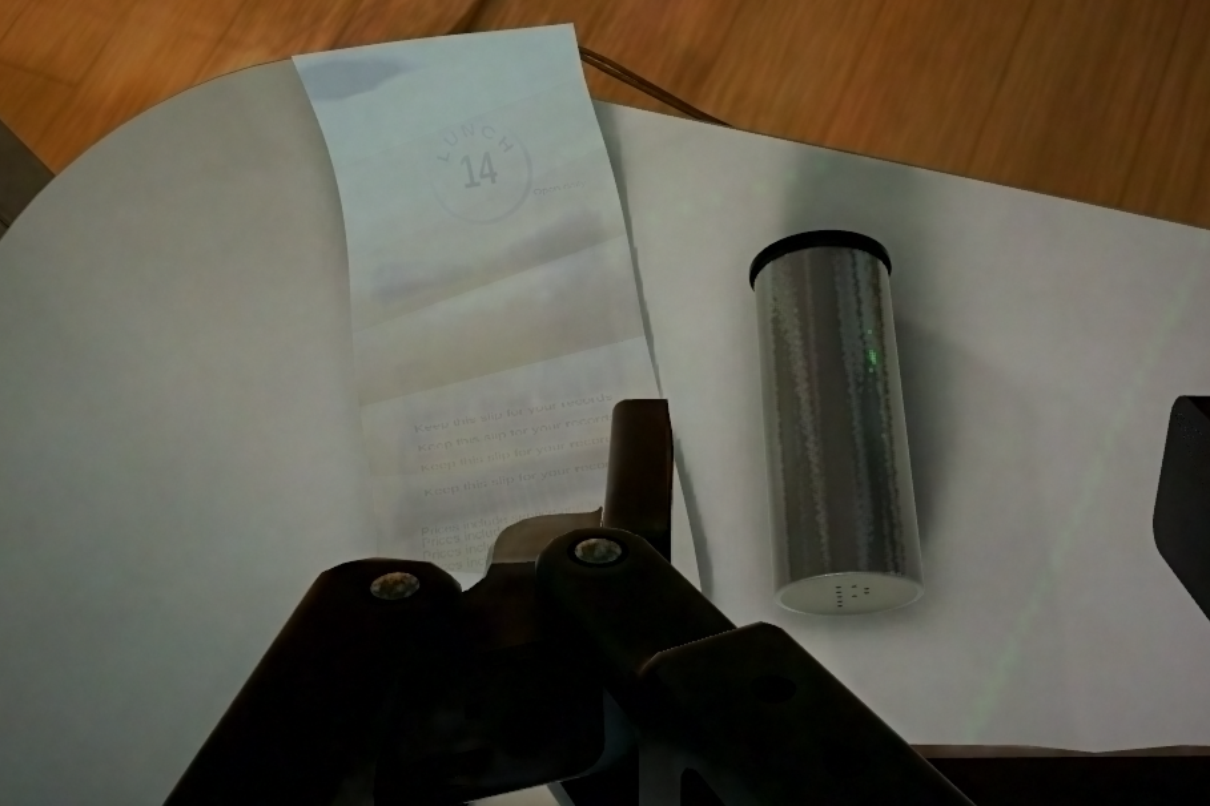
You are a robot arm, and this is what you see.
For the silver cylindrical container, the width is 1.2 inches.
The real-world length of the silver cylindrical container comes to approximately 3.4 inches.
